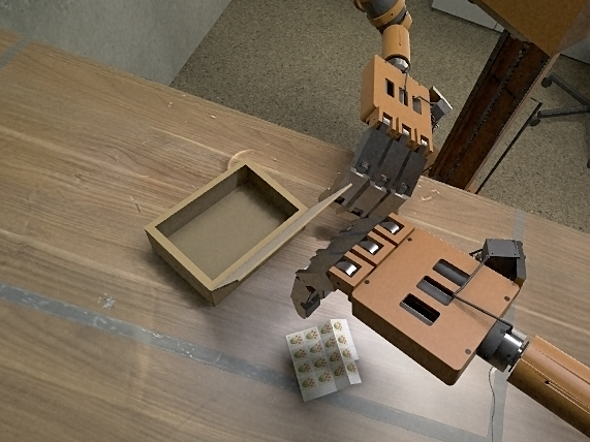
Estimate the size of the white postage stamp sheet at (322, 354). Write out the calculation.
True span ≈ 10.0 cm
Edge pixels: (314, 327), (334, 391)
Span in pixels = √((334 - 314)² + (391 - 327)²) = 67 px
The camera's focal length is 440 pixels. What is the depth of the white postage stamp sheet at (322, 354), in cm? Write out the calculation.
Depth = focal length × true span / span in pixels = 440 × 10.0 / 67 = 65.7 cm
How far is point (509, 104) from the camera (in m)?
1.20
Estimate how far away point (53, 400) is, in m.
0.58
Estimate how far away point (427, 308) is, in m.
0.44
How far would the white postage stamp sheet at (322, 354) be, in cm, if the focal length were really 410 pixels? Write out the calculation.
Depth = focal length × true span / span in pixels = 410 × 10.0 / 67 = 61.2 cm
